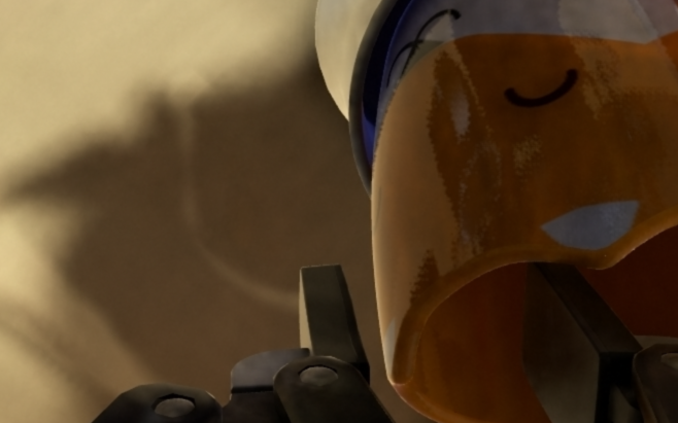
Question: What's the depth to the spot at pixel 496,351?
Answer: ~22.9 cm.

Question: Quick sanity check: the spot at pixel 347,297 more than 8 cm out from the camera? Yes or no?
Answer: Yes.

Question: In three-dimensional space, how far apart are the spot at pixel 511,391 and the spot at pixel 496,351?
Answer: ~1.0 cm.

